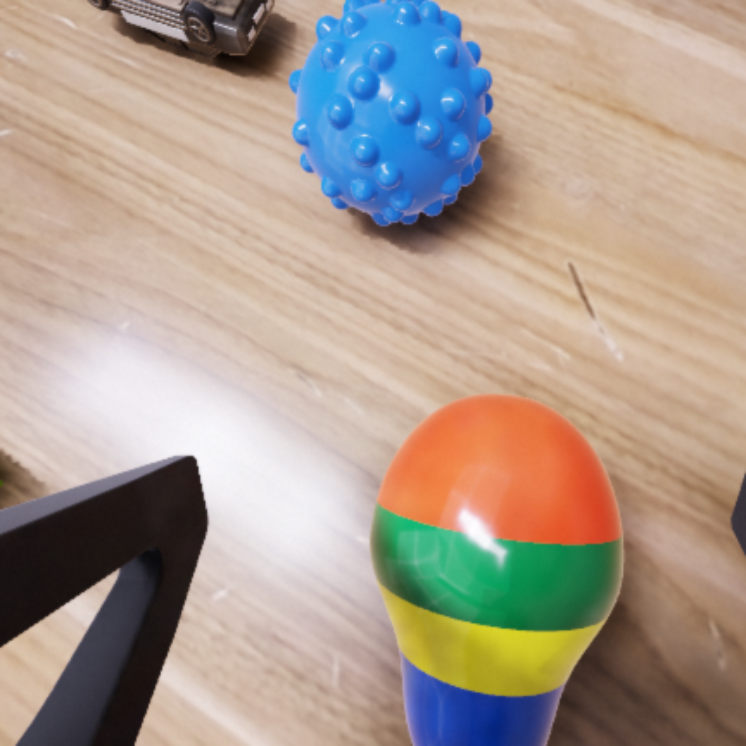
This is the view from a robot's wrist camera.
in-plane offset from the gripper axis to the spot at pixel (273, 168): 2.4 in left, 1.8 in up
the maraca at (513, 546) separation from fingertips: 0.8 in
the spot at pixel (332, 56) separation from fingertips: 4.5 in
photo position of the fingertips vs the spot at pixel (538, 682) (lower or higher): higher
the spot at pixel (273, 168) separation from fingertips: 5.9 in
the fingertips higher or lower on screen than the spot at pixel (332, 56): lower
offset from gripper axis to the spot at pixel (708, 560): 3.2 in right, 2.4 in down
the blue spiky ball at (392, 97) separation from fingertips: 4.0 in
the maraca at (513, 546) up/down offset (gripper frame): 0.7 in down
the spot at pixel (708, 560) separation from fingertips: 4.4 in
